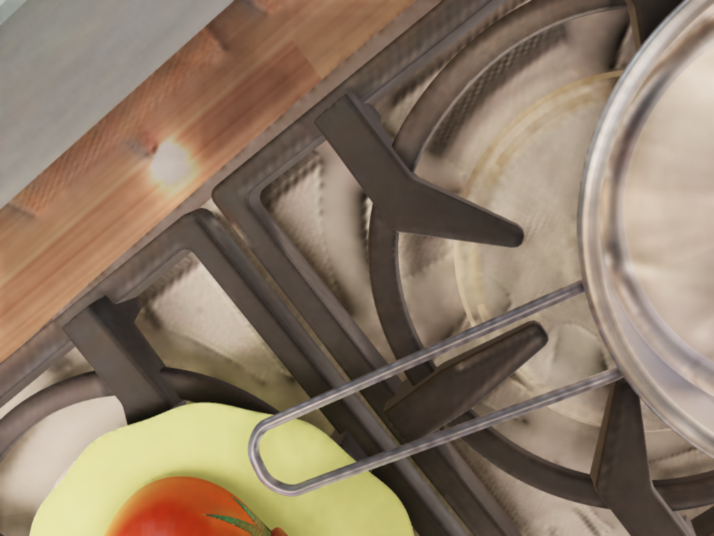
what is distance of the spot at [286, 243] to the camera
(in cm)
20.2 centimeters from the camera.
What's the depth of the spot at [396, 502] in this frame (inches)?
Roughly 7.1 inches from the viewpoint.
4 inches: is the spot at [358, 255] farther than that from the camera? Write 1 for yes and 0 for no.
1
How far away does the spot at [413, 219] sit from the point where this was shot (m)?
Estimated at 0.181 meters.
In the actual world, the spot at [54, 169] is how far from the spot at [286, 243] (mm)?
Around 69 millimeters.
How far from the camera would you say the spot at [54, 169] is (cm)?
Roughly 22.3 centimeters from the viewpoint.
